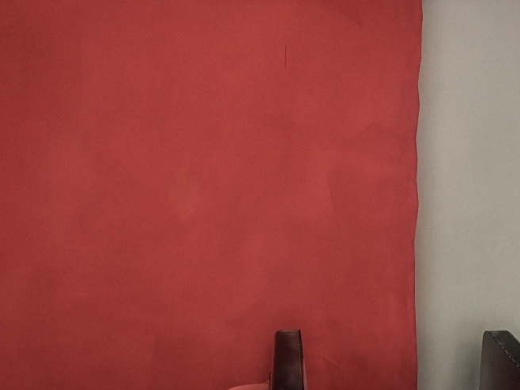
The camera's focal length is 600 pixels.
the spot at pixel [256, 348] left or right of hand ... left
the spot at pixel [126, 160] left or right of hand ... left
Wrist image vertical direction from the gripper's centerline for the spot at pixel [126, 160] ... up
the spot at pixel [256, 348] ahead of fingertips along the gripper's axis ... 0.8 cm
